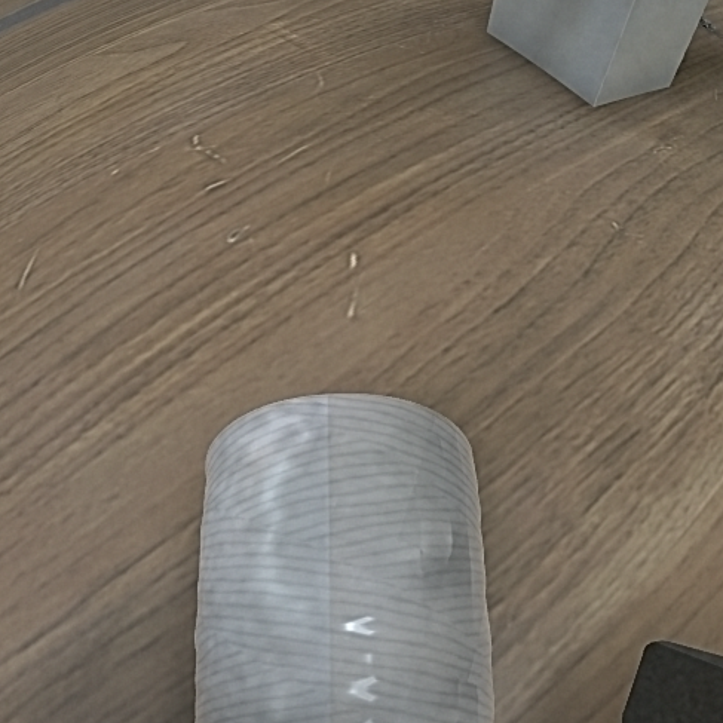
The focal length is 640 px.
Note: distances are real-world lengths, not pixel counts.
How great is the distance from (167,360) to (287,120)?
107 mm

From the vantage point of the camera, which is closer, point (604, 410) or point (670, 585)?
point (670, 585)

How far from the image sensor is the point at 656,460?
159 millimetres

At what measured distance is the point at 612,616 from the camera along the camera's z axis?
0.444 ft

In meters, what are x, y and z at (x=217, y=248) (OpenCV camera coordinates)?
(-0.041, -0.034, 0.182)

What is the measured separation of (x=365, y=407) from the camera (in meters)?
0.10

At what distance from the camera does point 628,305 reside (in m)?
0.19

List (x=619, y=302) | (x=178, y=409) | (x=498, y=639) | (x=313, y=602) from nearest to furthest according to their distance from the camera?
(x=313, y=602), (x=498, y=639), (x=178, y=409), (x=619, y=302)

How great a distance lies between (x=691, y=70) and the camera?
11.35 inches

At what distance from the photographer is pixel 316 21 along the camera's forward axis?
26.3cm

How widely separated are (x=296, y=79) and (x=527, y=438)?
0.16 metres

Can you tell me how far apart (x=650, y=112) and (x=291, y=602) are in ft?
0.87

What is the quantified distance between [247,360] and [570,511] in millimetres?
90

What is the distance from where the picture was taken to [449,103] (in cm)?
23.4

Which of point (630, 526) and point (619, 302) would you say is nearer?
point (630, 526)

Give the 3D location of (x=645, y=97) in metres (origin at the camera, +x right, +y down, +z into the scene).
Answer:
(0.130, -0.125, 0.261)

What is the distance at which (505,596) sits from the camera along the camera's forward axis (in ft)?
0.45
